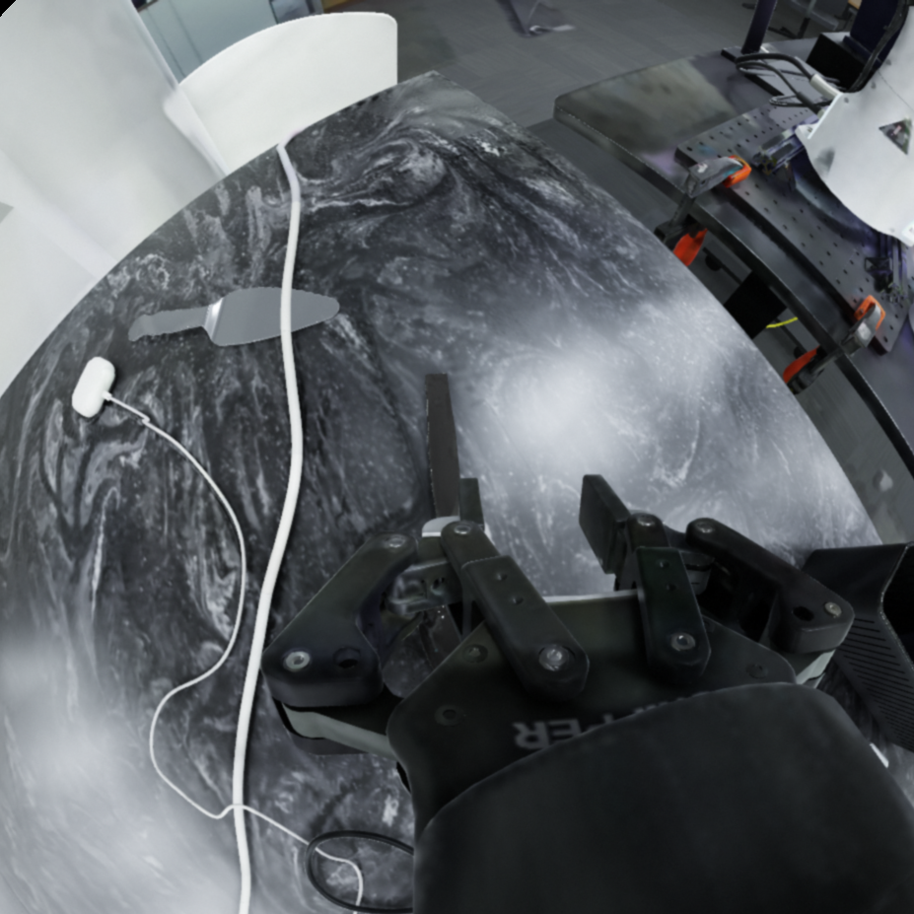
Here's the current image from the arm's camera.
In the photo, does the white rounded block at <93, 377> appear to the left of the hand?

Yes

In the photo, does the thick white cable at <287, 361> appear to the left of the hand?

Yes

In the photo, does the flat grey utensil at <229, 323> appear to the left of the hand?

Yes

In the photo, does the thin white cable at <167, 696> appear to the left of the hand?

Yes

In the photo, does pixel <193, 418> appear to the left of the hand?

Yes

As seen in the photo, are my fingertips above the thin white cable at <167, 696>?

Yes

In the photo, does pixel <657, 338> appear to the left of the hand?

No

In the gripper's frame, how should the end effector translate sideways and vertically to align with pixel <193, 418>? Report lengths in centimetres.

Left by 25.4 centimetres, then down by 1.1 centimetres

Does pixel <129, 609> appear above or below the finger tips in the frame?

Below

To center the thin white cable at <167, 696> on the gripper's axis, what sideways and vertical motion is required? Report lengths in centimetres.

Left by 26.9 centimetres, then down by 19.9 centimetres

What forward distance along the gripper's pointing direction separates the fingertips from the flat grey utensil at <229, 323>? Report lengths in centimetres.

23.1 centimetres

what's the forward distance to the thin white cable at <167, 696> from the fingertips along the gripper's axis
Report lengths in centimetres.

4.5 centimetres

